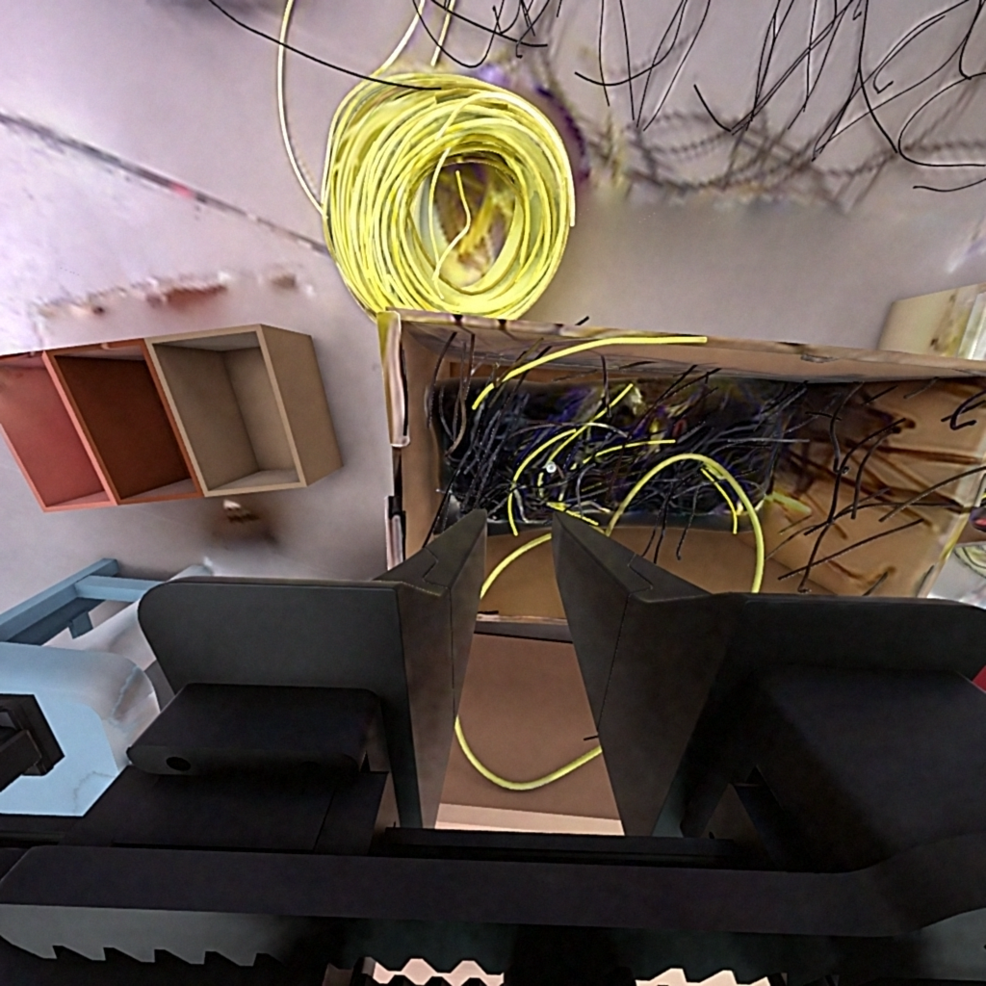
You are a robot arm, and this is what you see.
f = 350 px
jaw tips to the yellow wire coil @ (x=386, y=182) forward along the tool axis - 12 inches
left/right shift for the yellow wire coil @ (x=386, y=182) - left 4 inches
closest to claw, pixel (x=418, y=190) or pixel (x=707, y=487) - pixel (x=707, y=487)
